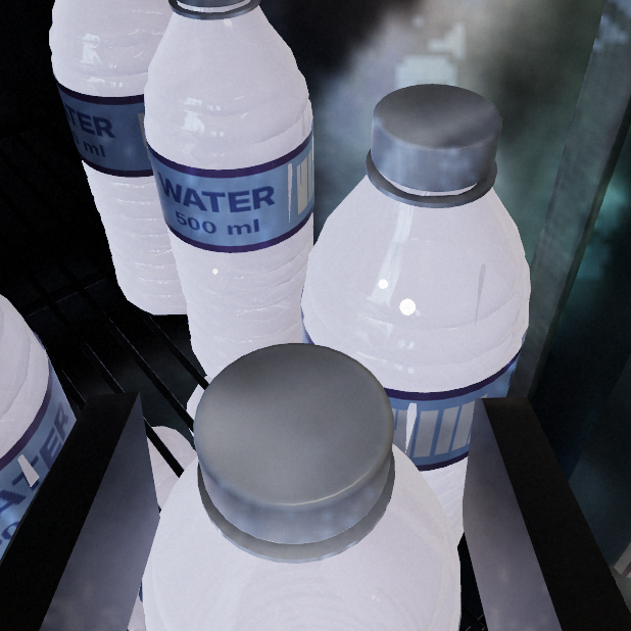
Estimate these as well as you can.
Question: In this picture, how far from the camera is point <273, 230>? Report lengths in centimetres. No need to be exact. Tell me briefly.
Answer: Looking through the camera, point <273, 230> is about 26 centimetres away.

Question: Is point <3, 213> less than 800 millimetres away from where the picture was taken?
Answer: yes

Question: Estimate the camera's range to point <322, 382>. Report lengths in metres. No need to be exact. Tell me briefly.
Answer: Looking through the camera, point <322, 382> is about 0.10 metres away.

